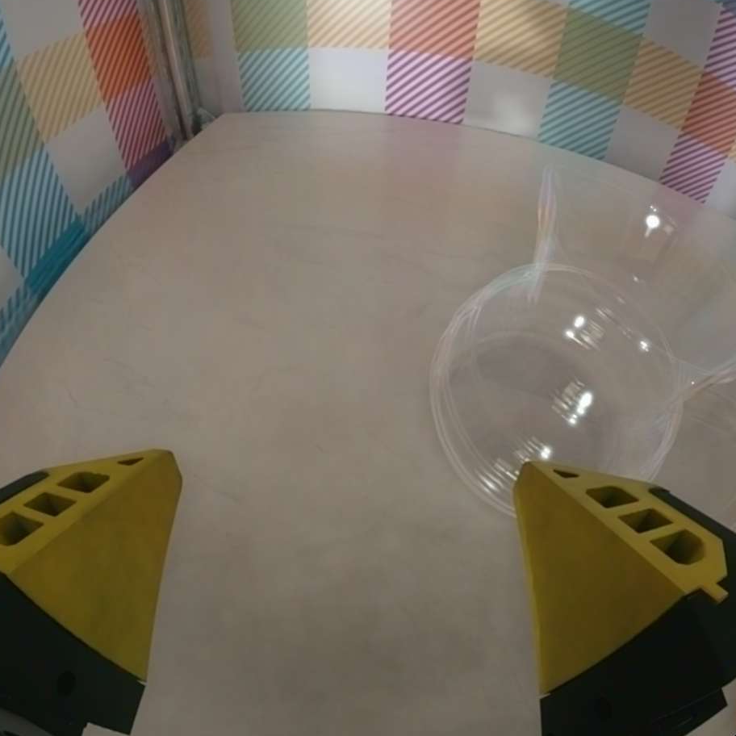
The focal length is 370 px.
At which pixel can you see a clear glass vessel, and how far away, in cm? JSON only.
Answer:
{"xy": [657, 339], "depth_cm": 12.5}

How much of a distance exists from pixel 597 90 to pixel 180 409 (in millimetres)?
471

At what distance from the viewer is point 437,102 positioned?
1.081 feet

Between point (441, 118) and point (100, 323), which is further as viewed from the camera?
point (441, 118)

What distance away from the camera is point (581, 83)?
0.266m

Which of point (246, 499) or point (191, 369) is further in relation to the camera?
point (191, 369)

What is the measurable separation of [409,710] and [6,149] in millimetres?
428

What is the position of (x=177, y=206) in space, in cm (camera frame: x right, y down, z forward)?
(-14.6, -12.4, 24.2)

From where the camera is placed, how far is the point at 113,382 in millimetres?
161

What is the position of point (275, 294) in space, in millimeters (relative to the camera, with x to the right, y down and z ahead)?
(-50, -39, 194)

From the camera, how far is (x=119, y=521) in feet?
0.203

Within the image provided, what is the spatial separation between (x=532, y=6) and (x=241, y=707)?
529 mm

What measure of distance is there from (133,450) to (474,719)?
18.1cm

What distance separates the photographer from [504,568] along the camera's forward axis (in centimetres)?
12.5

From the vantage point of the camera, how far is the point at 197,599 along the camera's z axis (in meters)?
0.114

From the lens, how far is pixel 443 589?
4.77 inches

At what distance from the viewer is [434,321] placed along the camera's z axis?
0.187m
